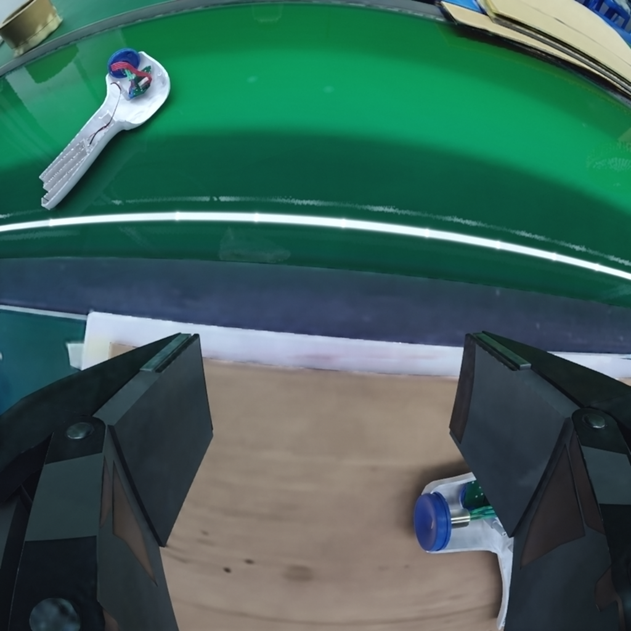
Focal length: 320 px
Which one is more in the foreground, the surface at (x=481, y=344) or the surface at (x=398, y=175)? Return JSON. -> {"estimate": "surface at (x=481, y=344)"}
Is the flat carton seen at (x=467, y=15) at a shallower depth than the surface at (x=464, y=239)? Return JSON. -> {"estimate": false}
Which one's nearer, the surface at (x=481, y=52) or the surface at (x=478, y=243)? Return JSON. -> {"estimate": "surface at (x=478, y=243)"}
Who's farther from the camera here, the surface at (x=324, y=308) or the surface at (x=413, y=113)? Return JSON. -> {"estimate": "surface at (x=413, y=113)"}
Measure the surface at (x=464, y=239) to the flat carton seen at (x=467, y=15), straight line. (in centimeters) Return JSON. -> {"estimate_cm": 28.8}
